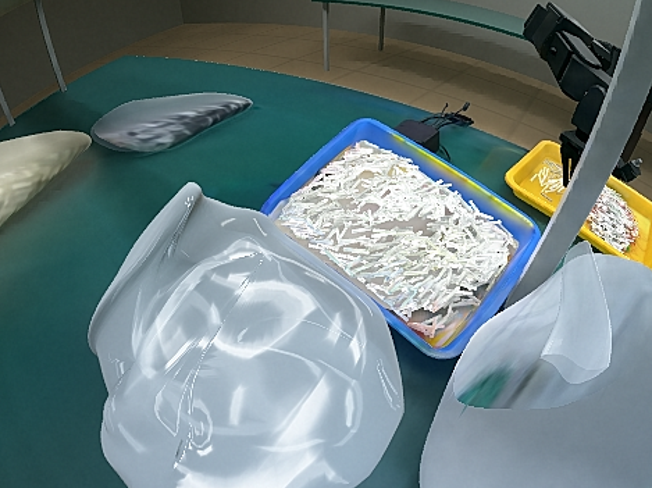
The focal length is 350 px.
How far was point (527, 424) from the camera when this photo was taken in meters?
0.184

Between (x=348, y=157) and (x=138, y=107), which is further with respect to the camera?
(x=138, y=107)

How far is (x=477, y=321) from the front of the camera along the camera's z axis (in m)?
0.348

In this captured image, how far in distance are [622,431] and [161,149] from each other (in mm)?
879

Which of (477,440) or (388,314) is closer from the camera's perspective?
(477,440)

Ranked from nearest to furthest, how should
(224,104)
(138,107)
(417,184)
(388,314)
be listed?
(388,314) < (417,184) < (224,104) < (138,107)

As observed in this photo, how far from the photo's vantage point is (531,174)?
598 mm

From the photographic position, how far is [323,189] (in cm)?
48.1

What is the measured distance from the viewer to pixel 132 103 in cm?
86.4

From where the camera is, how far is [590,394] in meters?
0.159

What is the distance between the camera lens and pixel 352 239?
42.8 centimetres

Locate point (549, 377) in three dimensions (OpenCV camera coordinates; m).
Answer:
(0.160, 0.096, 0.198)

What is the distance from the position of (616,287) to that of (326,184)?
0.379 metres

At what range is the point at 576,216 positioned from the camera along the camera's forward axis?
26.6 cm

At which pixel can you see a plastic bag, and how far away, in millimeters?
[221,364], 291 millimeters

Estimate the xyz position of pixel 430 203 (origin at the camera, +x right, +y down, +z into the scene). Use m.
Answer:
(0.137, -0.054, 0.440)

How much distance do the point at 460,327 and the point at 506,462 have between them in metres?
0.205

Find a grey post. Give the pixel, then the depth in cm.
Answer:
(637, 66), 15.6 cm

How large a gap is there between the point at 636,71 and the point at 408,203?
12.28 inches
